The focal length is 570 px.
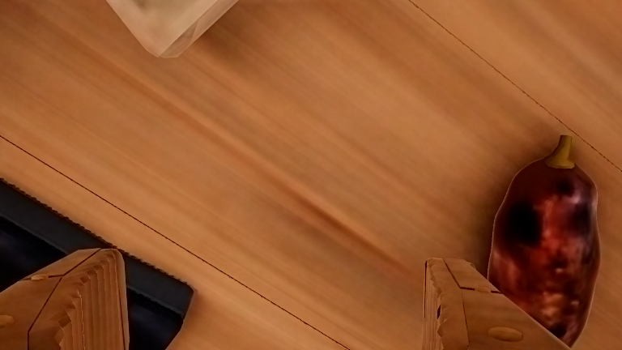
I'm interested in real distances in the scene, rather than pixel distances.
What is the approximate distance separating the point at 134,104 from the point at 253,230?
7.9 centimetres

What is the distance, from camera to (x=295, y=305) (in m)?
0.291

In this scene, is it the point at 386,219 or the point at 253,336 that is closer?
the point at 386,219

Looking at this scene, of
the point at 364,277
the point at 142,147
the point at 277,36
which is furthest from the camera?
the point at 364,277

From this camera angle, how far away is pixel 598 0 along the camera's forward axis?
0.222 metres

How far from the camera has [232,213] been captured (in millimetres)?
270

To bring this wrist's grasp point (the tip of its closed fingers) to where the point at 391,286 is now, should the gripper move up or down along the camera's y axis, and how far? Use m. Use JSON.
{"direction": "down", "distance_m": 0.022}

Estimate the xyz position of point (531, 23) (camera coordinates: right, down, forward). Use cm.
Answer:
(8.8, -6.0, 22.7)

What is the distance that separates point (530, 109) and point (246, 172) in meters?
0.126

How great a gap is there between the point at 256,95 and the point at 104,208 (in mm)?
94

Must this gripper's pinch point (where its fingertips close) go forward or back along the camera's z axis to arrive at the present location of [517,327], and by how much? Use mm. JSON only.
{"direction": "back", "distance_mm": 68}

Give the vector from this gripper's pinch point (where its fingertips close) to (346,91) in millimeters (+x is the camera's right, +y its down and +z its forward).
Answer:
(27, -69, 93)

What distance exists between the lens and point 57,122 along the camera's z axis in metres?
0.254

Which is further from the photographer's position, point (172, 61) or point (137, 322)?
point (137, 322)

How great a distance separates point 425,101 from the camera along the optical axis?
242mm

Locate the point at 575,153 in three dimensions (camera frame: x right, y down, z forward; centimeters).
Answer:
(11.5, -0.9, 24.9)

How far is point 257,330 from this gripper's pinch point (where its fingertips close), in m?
0.158

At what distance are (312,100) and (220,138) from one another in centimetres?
4.5

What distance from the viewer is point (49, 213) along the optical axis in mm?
269

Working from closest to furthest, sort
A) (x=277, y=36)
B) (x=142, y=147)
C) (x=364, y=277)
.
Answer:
(x=277, y=36) < (x=142, y=147) < (x=364, y=277)

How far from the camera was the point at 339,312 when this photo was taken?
29.1cm

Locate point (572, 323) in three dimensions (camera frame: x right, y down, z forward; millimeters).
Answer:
(111, 63, 243)

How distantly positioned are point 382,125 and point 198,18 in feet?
0.336

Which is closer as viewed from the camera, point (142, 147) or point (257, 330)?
point (142, 147)

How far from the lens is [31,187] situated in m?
0.269

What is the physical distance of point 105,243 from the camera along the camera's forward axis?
0.908 ft

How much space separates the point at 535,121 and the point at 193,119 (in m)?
0.148
